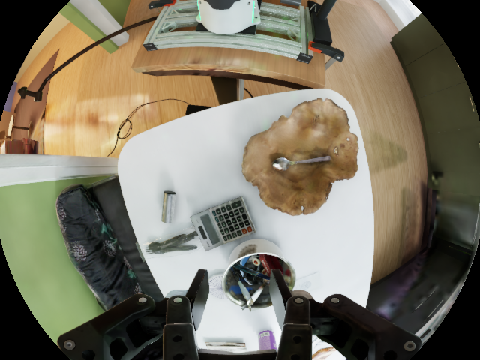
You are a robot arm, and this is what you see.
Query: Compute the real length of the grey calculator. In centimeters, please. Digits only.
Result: 14.3
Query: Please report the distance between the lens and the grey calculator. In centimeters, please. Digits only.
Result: 41.7
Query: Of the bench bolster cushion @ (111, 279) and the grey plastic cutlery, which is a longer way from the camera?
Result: bench bolster cushion
